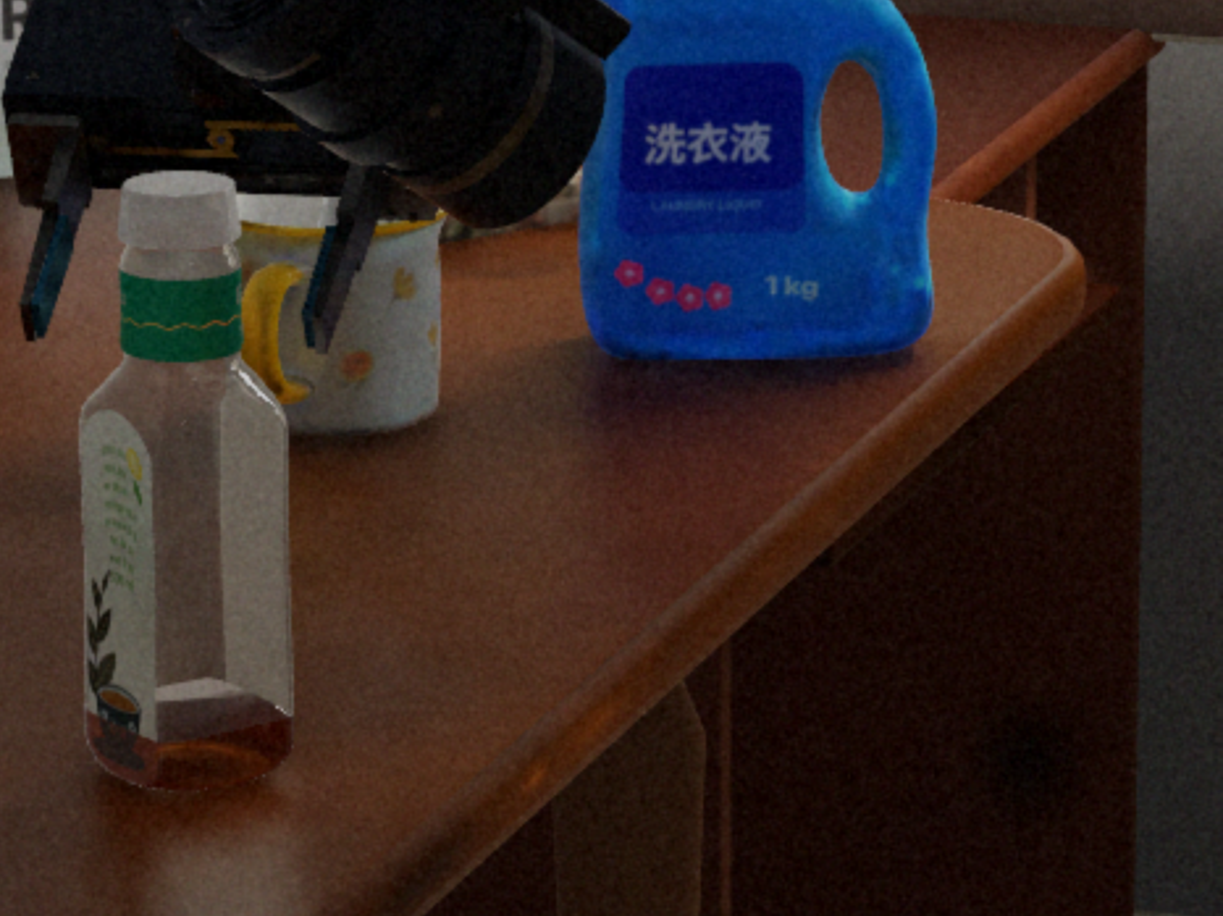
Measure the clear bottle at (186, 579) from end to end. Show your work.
Real size ≈ 18.8 cm
Edge pixels: (180, 249), (190, 789)
Size in pixels = √((190 − 180)² + (789 − 249)²) = 540 px
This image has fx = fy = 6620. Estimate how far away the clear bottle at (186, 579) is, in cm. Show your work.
Depth = focal length × real size ÷ size in pixels = 6620 × 18.8 ÷ 540 = 230.5 cm
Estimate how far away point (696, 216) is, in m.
2.810
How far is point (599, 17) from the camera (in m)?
2.197
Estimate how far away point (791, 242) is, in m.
2.807
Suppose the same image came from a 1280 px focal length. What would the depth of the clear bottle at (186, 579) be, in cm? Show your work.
Depth = focal length × real size ÷ size in pixels = 1280 × 18.8 ÷ 540 = 44.6 cm
